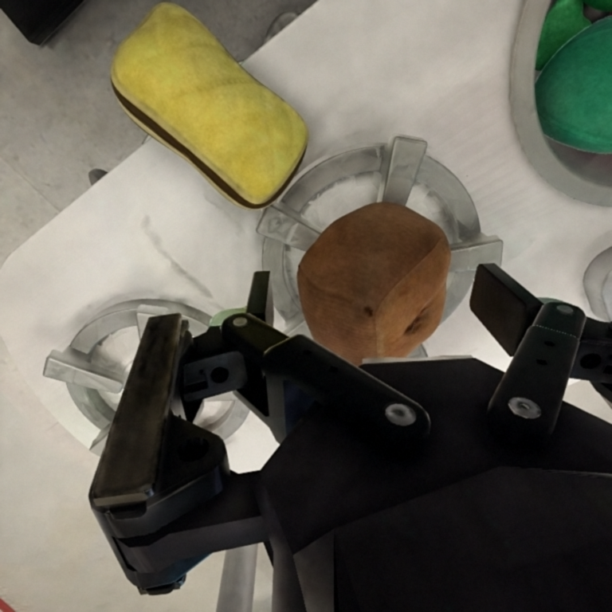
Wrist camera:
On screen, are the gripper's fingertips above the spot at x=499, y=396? Yes.
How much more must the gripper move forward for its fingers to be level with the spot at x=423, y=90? Approximately 6.6 cm.
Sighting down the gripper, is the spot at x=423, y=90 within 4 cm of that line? No.
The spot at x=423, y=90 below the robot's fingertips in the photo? No.
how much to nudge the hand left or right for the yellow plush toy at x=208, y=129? 6.6 cm left.
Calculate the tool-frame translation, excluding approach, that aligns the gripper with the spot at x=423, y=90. 3.5 cm right, 7.2 cm up.
